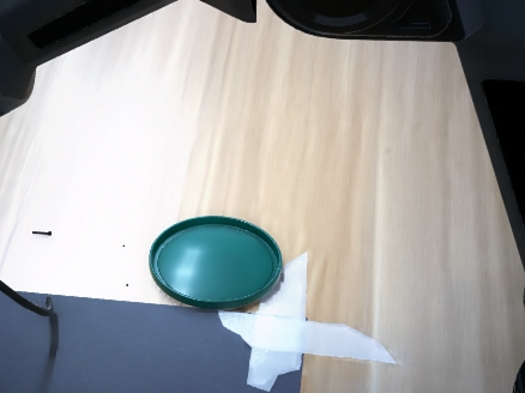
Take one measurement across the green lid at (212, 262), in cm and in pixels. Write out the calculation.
True size: about 8.9 cm
Opposite edges: (148, 262), (281, 262)
Size in pixels = 281 - 148 = 133 px
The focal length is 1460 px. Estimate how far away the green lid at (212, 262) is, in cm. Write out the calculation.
Distance = focal length * true size / size in pixels = 1460 * 8.9 / 133 = 97.7 cm
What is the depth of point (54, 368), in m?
0.906
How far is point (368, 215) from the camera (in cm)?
102.7
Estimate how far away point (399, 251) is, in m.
0.999
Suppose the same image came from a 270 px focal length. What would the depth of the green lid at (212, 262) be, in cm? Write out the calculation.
Distance = focal length * true size / size in pixels = 270 * 8.9 / 133 = 18.1 cm
